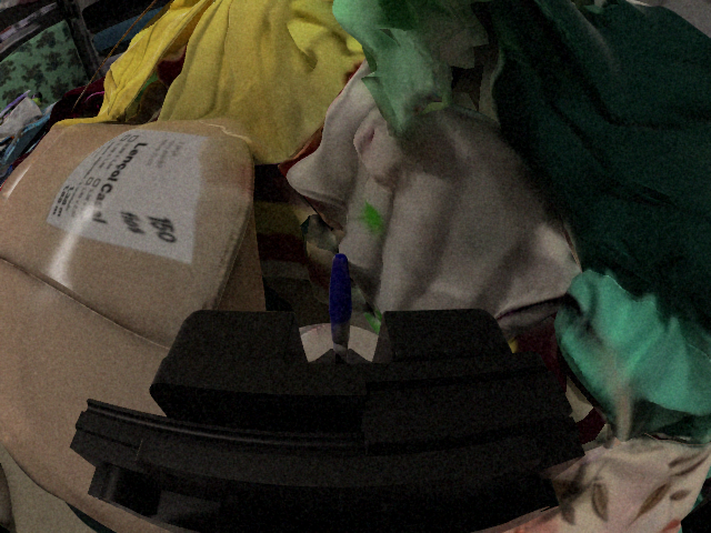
**Question:** hey which is further back, the point at column 614, row 84 or the point at column 606, row 371
**Answer:** point at column 614, row 84

**Question:** the point at column 198, row 59 vs the point at column 132, row 187, which is further away
**Answer:** point at column 198, row 59

**Question:** How far apart are the point at column 198, row 59 and the point at column 606, row 371 in real space, point to point, in cm? Number only.
**Answer:** 33.3

**Question:** is the point at column 559, row 319 more distant from the lens than the point at column 173, row 37
Return a boolean.
**Answer:** false

**Question:** Measure the straight-line distance from the point at column 173, row 37 to the point at column 614, row 84. (Unit: cm) Number only.
**Answer:** 34.6

**Question:** what is distance of the point at column 236, row 244 to the camera
(Unit: cm) Number only.
**Answer:** 17.5

